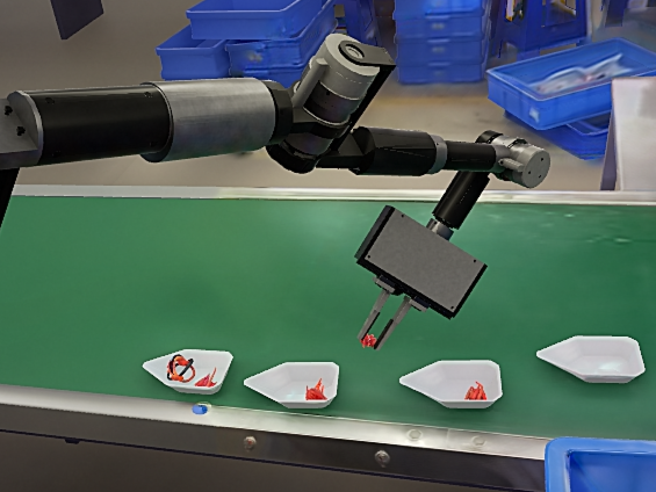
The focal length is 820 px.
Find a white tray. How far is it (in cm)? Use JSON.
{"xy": [429, 378], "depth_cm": 112.9}
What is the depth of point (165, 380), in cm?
120.7
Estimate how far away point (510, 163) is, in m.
1.011
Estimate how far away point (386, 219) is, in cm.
106.8
